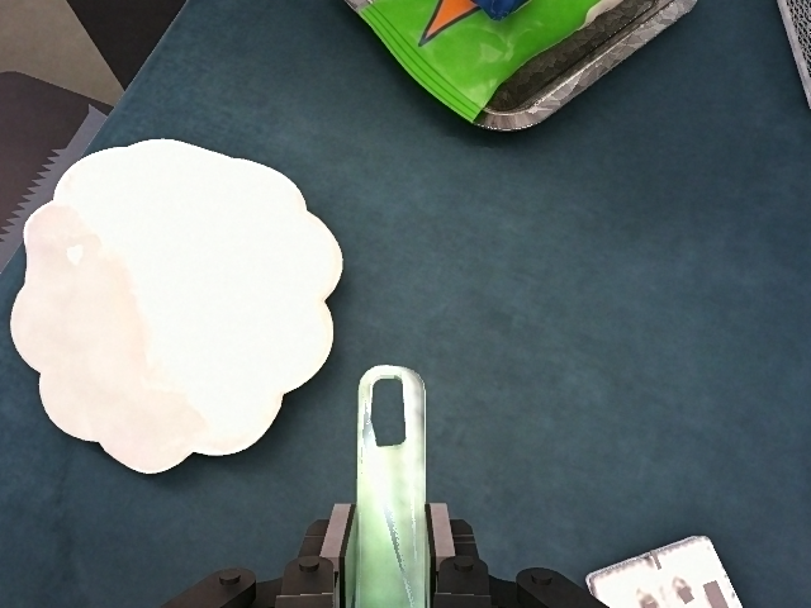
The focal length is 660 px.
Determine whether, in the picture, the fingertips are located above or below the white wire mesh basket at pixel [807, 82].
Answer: Below
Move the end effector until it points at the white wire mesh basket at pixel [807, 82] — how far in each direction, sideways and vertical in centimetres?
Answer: 24.1 cm right, 18.1 cm up
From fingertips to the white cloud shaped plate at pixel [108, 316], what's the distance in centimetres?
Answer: About 19.7 cm
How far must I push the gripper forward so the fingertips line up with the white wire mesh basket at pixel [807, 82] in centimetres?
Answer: About 20.9 cm
